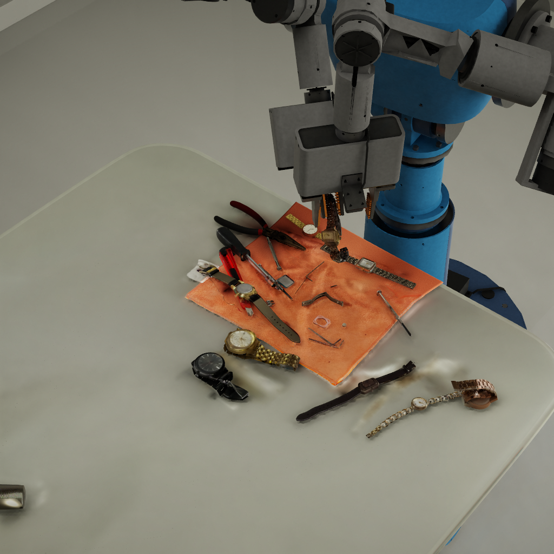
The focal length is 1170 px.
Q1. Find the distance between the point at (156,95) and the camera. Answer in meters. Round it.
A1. The distance between the lens and the point at (156,95) is 3.5 m.

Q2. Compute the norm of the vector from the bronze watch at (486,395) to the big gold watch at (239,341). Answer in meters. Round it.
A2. The direct distance between the bronze watch at (486,395) and the big gold watch at (239,341) works out to 0.4 m.

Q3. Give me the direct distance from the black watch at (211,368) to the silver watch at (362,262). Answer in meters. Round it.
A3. The actual distance between the black watch at (211,368) and the silver watch at (362,262) is close to 0.3 m.

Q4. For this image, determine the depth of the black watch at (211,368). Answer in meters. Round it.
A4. The depth at the black watch at (211,368) is 1.7 m.

